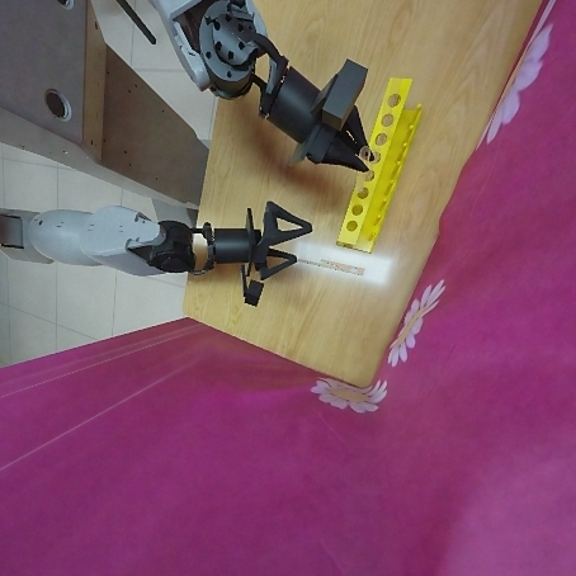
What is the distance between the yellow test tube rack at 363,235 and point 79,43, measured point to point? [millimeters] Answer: 566 mm
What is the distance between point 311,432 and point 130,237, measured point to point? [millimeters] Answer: 412 mm
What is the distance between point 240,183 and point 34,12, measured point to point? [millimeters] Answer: 426 mm
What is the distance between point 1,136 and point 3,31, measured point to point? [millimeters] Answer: 209 mm
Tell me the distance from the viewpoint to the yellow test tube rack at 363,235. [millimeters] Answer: 626 mm
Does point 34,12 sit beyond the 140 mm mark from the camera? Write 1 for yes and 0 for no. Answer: 1
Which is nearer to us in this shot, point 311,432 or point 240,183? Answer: point 311,432
